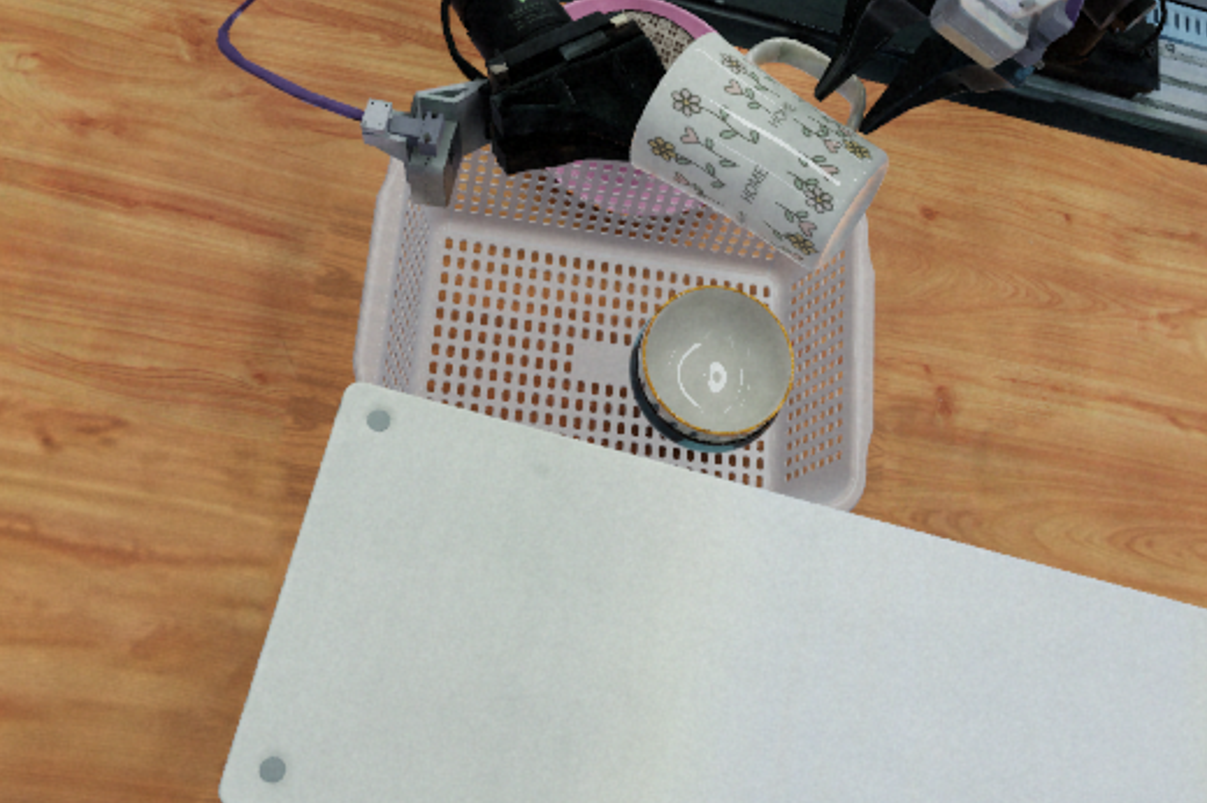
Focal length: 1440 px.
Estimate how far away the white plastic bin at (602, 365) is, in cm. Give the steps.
Real size: about 35.6 cm
Edges: (366, 256), (872, 366)
Size in the image = sqrt((872 - 366)^2 + (366 - 256)^2) = 518 px
Depth = focal length * real size / size in the image = 1440 * 35.6 / 518 = 99.0 cm
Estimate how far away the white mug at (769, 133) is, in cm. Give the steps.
Real size: about 13.7 cm
Edges: (666, 73), (874, 196)
Size in the image = sqrt((874 - 666)^2 + (196 - 73)^2) = 242 px
Depth = focal length * real size / size in the image = 1440 * 13.7 / 242 = 81.5 cm
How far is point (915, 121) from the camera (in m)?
1.245
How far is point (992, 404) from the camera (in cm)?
117.1
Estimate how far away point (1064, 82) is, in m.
1.308
